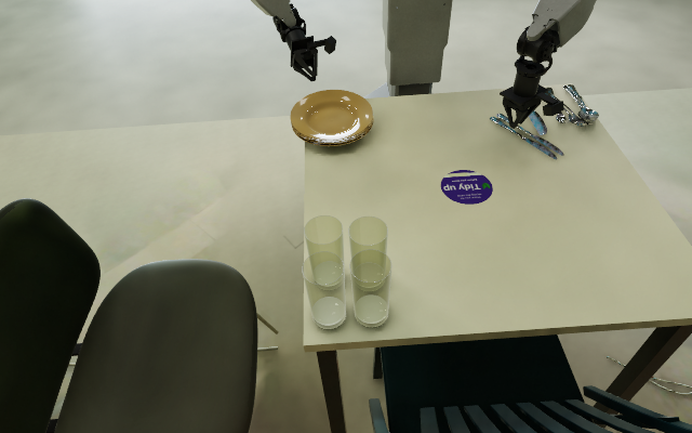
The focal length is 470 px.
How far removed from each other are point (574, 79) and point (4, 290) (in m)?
2.889

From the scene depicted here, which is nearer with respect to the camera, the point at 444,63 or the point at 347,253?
the point at 347,253

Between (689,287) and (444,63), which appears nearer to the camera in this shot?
(689,287)

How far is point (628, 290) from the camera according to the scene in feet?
2.973

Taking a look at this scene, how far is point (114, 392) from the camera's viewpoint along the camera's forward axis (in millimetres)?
1059

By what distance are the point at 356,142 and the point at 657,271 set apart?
2.430 ft

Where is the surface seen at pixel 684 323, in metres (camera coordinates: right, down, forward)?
(0.623, 0.196, 0.871)

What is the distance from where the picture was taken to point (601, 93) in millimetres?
2668

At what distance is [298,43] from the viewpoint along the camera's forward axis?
1321 mm

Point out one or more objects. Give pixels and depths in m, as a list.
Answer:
- clear glass (319,280): 0.870 m
- tan plate (354,115): 1.312 m
- silver knife (546,152): 1.196 m

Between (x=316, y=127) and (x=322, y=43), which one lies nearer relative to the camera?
(x=316, y=127)

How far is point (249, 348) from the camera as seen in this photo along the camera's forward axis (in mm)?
1150

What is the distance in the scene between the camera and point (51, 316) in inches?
43.43

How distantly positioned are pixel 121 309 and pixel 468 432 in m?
0.892

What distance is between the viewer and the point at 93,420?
3.326 feet

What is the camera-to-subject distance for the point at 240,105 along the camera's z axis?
2.756 m

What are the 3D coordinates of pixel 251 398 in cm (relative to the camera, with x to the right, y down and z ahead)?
(-21.3, 41.0, 106.8)

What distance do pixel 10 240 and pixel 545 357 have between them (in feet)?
4.099
